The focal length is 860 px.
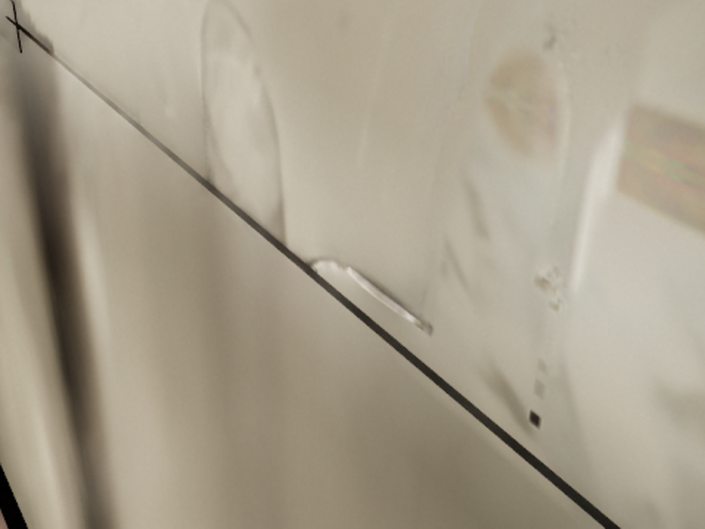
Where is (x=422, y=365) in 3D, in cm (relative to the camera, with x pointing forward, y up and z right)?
(26.1, -3.1, 2.1)

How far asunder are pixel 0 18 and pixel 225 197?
373 mm

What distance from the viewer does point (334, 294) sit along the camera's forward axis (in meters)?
0.295

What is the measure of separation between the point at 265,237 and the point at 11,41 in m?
0.392

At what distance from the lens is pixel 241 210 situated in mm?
351

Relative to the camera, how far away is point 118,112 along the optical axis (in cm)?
44.8

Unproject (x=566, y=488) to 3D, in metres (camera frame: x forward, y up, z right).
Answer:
(0.216, -0.057, 0.054)

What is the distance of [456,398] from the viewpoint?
0.810 feet

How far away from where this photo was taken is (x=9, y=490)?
1.451 metres

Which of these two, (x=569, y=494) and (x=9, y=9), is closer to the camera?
(x=569, y=494)

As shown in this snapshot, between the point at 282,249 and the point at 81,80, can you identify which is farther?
the point at 81,80

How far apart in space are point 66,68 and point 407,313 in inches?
13.28

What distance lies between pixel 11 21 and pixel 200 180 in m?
0.313

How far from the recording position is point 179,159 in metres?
0.396

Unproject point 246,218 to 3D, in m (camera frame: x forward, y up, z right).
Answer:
(0.345, 0.019, -0.043)

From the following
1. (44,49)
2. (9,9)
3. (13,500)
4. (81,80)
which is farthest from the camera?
(13,500)

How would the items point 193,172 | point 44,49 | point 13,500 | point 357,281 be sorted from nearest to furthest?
point 357,281 → point 193,172 → point 44,49 → point 13,500

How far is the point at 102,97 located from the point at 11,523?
1.126 metres

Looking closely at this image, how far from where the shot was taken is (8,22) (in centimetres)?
61.7

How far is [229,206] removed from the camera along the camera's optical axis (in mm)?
354

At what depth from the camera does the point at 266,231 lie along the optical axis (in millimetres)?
335

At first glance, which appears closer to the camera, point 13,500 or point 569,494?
point 569,494
